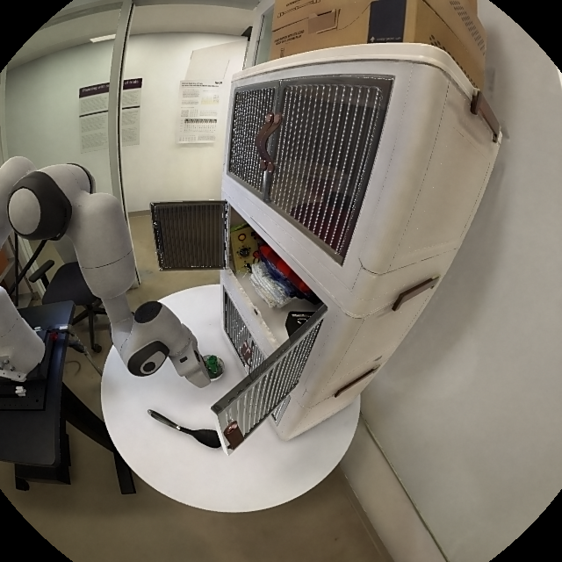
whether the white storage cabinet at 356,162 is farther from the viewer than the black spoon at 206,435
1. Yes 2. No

2.

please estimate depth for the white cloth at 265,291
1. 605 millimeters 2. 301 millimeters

1.

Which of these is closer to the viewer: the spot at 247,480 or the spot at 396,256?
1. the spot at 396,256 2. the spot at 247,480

1.

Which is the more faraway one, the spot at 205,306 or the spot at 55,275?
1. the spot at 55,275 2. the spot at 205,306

1.

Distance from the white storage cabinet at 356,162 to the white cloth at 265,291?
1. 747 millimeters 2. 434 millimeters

2.

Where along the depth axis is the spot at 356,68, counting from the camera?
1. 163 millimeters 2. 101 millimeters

1.

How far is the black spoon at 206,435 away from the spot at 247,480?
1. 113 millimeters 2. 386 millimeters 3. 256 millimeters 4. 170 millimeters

4.

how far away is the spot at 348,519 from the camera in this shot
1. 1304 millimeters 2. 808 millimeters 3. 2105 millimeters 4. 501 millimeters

2.

